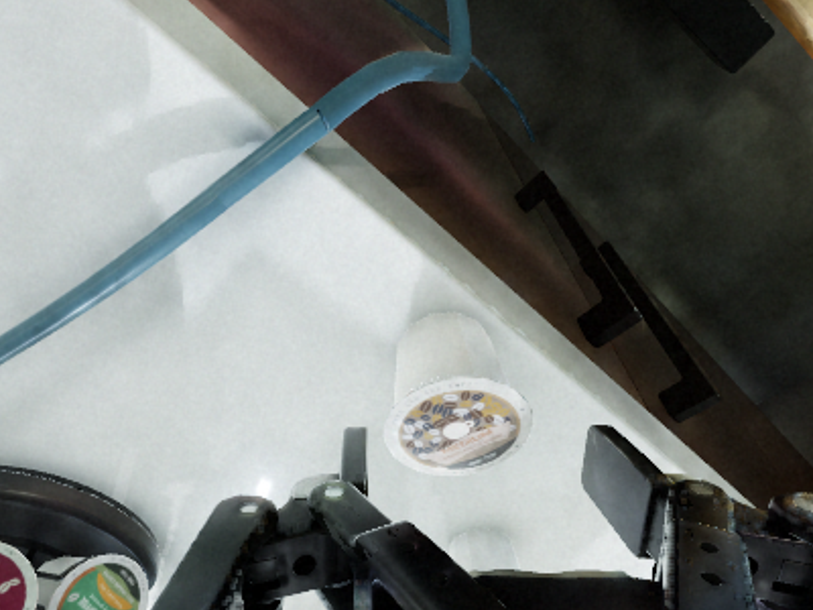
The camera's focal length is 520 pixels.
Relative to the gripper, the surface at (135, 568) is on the left.
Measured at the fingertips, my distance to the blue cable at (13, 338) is 155 mm.
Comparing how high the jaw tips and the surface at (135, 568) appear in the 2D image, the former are higher.
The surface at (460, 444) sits 13 mm from the gripper's fingertips.
